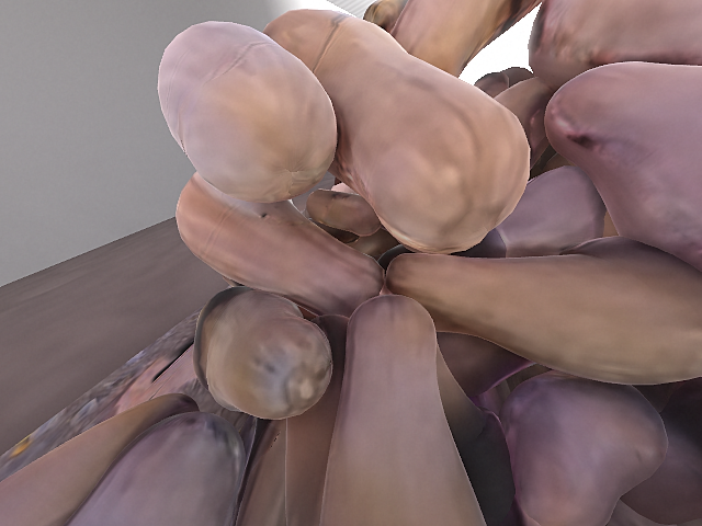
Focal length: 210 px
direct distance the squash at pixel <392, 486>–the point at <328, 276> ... 7 in
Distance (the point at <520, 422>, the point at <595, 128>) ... 11 in
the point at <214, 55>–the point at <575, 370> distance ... 15 in
